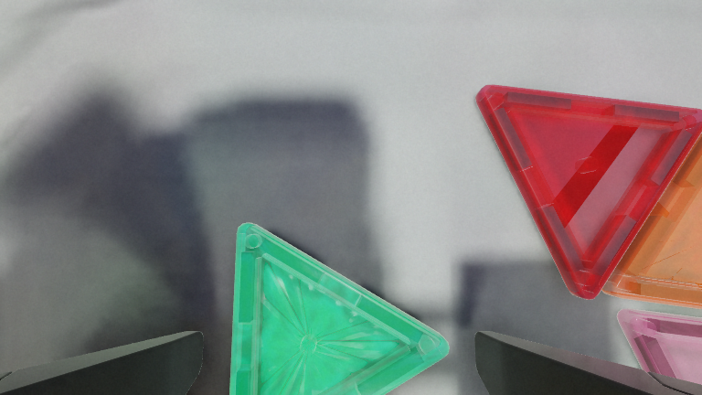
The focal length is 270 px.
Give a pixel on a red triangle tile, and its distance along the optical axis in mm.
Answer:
(557, 158), 83 mm

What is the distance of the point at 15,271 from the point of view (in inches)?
3.35

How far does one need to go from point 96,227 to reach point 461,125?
0.407ft

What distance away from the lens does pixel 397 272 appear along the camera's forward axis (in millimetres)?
85

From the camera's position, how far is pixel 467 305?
0.275ft

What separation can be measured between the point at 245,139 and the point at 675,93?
147 millimetres

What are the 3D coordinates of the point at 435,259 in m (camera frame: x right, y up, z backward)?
(0.027, -0.020, -0.085)

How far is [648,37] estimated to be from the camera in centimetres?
9.3

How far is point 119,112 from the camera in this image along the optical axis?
9.0 centimetres

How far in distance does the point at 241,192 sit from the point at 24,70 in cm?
8.8

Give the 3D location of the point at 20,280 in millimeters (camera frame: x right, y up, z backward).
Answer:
(-105, -26, -85)

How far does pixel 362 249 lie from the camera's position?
0.086m

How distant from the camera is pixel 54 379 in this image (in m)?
0.040

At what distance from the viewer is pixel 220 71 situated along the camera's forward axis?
0.092 m

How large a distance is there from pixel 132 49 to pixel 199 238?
0.070 m

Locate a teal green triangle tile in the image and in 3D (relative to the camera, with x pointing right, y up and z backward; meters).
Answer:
[333, 320], at (-0.005, -0.036, -0.078)
